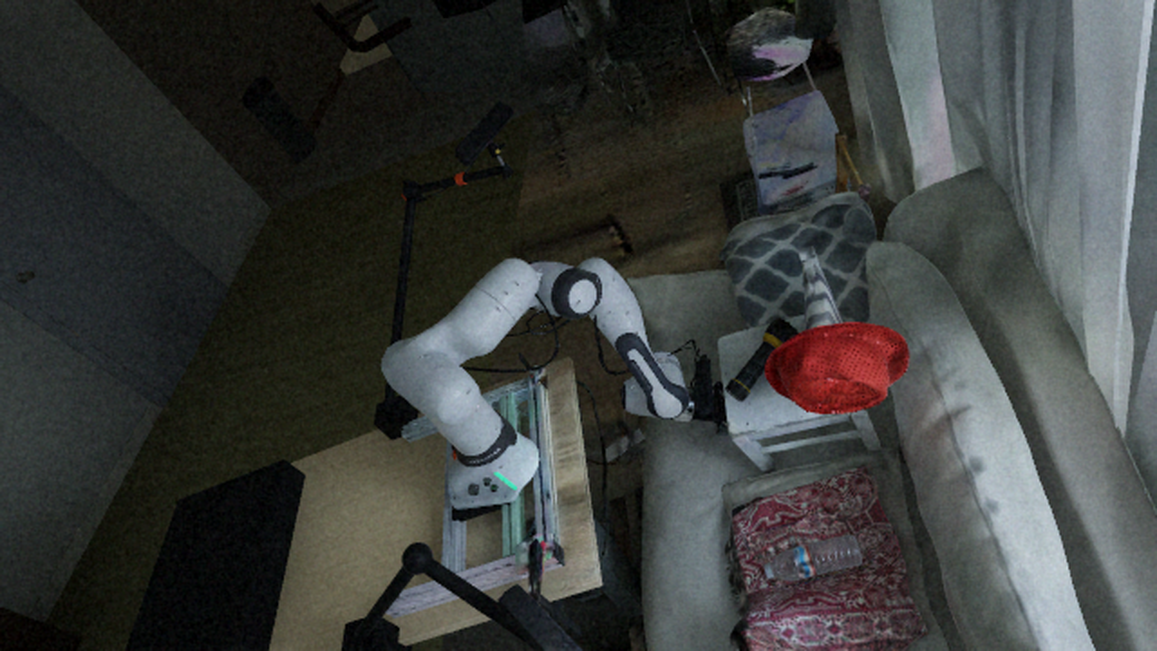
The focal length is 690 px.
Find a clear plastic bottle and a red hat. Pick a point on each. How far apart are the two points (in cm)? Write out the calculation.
Clear plastic bottle: pixel (801, 556), depth ≈ 142.1 cm
Red hat: pixel (832, 386), depth ≈ 125.7 cm
Offset in the image plane ≈ 36.2 cm
Depth offset = 142.1 − 125.7 = 16.4 cm
Distance = √(offset in the image plane² + depth offset²) = √(36.2² + 16.4²) = 39.7 cm
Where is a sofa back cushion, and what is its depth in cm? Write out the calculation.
Pixel: (942, 425)
Edge pixels: (908, 470), (1023, 434)
Span in the image = √((1023 − 908)² + (470 − 434)²) = 121 px
True span ≈ 21.6 cm
Depth = focal length × true span ÷ span in the image = 690 × 21.6 ÷ 121 = 123.2 cm
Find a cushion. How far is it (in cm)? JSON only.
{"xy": [912, 554], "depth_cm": 140.0}
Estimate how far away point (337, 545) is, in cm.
168.3
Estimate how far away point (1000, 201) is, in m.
1.596
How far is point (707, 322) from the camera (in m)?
1.904
